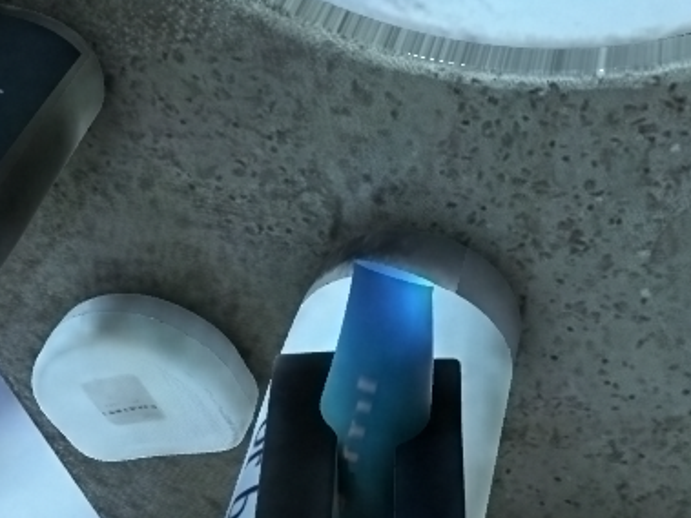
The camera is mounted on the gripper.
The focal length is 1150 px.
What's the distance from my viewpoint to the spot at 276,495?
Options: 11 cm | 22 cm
11 cm

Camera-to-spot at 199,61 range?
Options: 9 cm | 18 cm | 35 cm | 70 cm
35 cm

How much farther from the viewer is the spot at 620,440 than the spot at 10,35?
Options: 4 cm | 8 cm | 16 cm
8 cm

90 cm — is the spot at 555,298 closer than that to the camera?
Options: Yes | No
Yes

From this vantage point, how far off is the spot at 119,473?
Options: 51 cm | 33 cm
51 cm

